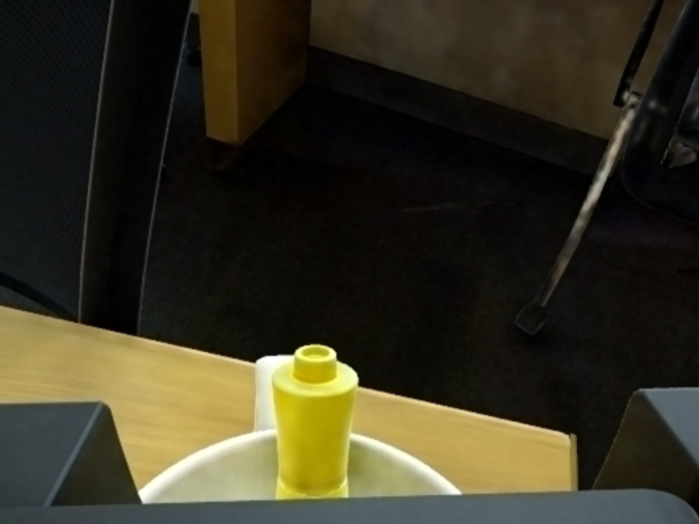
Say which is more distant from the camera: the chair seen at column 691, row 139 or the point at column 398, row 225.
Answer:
The point at column 398, row 225.
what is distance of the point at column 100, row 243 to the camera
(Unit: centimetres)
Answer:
Approximately 28.2 cm.
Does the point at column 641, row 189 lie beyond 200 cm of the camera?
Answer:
No.
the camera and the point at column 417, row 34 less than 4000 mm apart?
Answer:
Yes.
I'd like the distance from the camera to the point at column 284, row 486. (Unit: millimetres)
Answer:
Approximately 154 mm.
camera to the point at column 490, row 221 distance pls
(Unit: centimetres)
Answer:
Approximately 150.6 cm.
